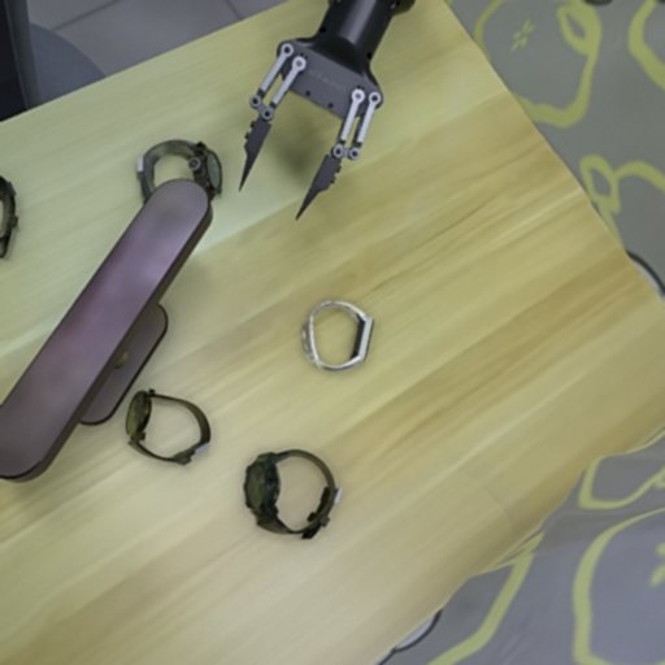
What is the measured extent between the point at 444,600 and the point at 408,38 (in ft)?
1.95

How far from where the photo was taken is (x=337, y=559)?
2.094 feet

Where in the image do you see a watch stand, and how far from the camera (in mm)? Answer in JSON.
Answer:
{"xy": [90, 396], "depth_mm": 485}

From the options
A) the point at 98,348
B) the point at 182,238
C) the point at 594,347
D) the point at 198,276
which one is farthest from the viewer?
the point at 594,347

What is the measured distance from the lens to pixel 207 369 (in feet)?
2.15

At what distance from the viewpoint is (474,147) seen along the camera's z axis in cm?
78.3

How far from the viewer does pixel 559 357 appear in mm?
740

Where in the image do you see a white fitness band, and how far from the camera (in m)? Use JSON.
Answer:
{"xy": [360, 344], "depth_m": 0.676}

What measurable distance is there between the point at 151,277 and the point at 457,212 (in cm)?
37.1

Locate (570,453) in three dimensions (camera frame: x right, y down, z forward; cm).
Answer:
(23.9, 12.2, 71.5)

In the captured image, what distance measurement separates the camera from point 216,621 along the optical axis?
60.3 cm

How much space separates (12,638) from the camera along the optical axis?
1.859 feet

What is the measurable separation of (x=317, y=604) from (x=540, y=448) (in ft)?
0.87

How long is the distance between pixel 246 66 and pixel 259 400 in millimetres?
352

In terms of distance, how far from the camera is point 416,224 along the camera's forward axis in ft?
2.44

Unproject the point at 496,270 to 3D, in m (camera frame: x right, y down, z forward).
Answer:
(0.173, -0.065, 0.750)

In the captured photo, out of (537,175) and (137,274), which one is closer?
(137,274)

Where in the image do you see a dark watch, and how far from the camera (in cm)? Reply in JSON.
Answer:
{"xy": [142, 403], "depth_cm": 60.3}

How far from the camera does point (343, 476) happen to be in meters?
0.66

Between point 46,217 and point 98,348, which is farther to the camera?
point 46,217
